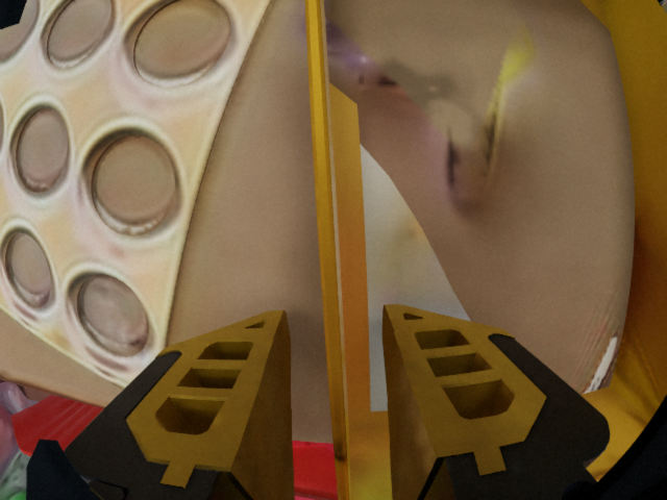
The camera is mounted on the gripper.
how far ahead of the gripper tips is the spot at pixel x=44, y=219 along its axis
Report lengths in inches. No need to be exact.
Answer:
The spot at pixel x=44, y=219: 1 inch.
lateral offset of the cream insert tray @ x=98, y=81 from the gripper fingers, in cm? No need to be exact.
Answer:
About 9 centimetres to the left, I think.
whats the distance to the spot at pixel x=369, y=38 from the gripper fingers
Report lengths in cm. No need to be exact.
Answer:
Roughly 9 centimetres.
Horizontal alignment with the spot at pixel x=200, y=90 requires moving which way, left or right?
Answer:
Left.
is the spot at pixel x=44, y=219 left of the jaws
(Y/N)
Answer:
Y
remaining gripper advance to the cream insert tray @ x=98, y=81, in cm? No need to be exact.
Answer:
The cream insert tray @ x=98, y=81: 4 centimetres.
